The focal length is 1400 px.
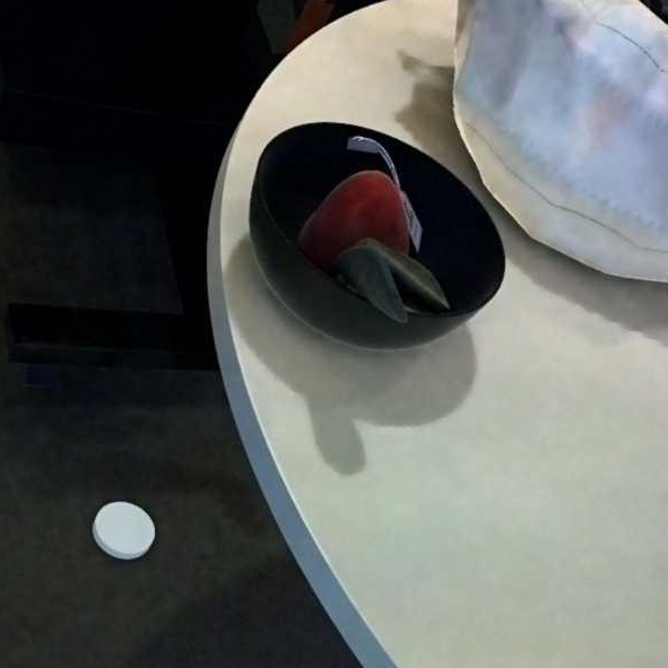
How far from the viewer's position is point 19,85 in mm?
1814

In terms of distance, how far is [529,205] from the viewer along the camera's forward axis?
1007 millimetres

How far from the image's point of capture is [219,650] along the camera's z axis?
1.592m

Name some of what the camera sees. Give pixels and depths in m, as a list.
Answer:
- red toy fruit [378, 232]: 0.865 m

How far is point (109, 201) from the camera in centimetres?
202.1

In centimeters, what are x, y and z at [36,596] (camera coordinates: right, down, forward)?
(-32.8, 28.9, 154.4)

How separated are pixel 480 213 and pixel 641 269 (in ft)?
0.548

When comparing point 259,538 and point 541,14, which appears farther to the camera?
point 259,538

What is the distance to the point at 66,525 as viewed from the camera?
5.319 ft

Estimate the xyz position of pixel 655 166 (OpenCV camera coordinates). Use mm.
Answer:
(222, -116, 970)

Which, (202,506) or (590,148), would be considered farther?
(202,506)

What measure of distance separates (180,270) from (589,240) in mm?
931

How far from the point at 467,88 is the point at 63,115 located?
96.8 cm

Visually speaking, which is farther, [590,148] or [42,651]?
[42,651]

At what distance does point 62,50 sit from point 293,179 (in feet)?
3.528

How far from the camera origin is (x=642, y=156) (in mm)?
969

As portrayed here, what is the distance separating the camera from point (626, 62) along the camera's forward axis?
37.78 inches

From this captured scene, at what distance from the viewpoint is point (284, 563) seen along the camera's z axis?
5.617ft
